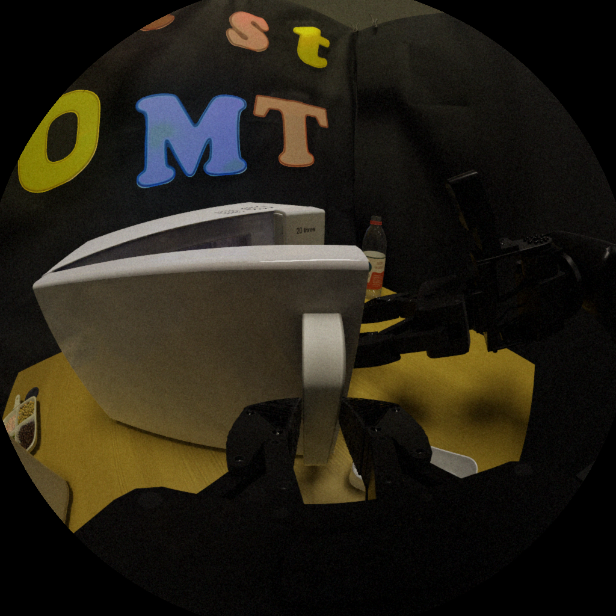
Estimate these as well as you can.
From the lens, the white microwave at <210, 351> is about 6 inches away.
From the lens, point <336, 304> is about 5 inches away.
From the lens, point <482, 303> is about 6 inches away.
From the lens, point <205, 265> is about 4 inches away.
From the lens, point <287, 368> is about 6 inches away.
From the lens, point <201, 277> is about 5 inches away.
Comparing point <107, 293> and point <264, 464>, the more distant object is point <107, 293>.
